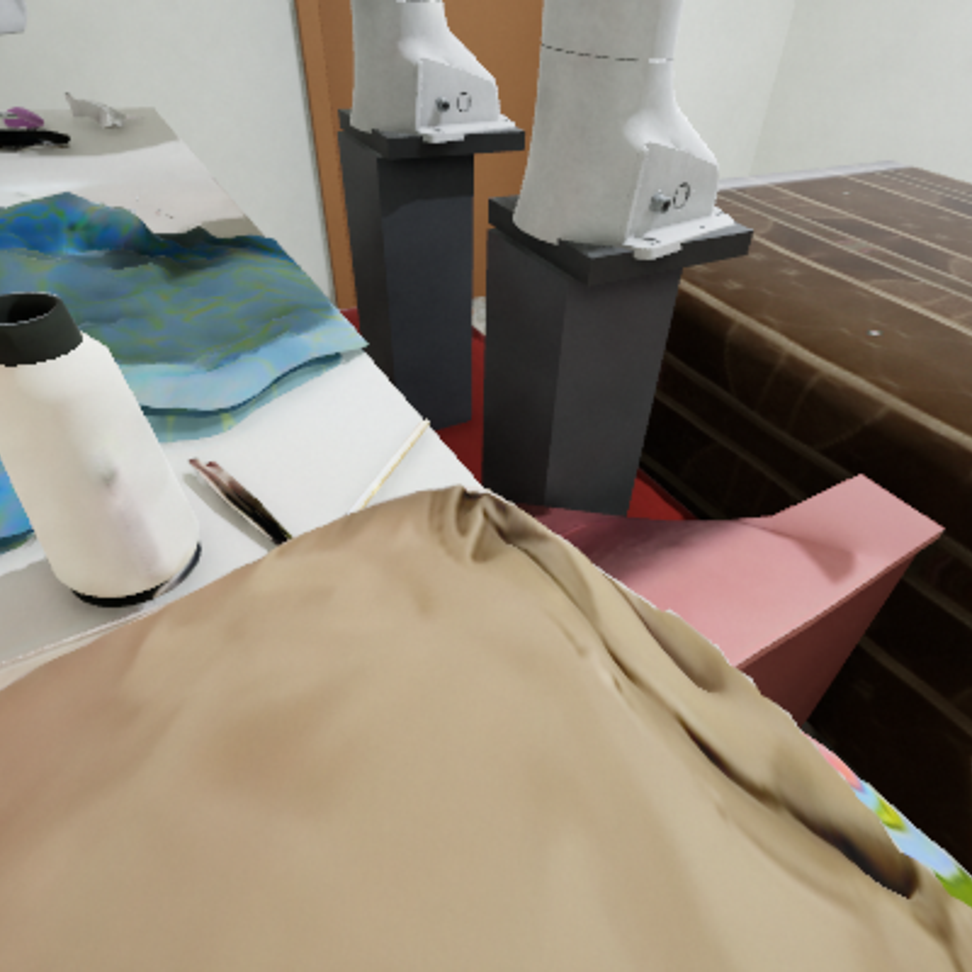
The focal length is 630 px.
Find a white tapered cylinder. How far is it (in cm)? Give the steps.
Location: (76, 426)
Edge pixels: (0, 295), (152, 599)
Size in pixels = sqrt((152 - 0)**2 + (599 - 295)**2) = 340 px
Real size ~ 11.9 cm
Distance = focal length * real size / size in pixels = 630 * 11.9 / 340 = 22.1 cm
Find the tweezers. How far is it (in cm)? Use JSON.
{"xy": [256, 511], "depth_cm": 29.3}
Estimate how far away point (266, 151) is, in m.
1.93
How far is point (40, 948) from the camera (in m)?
0.10
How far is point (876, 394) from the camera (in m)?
0.82
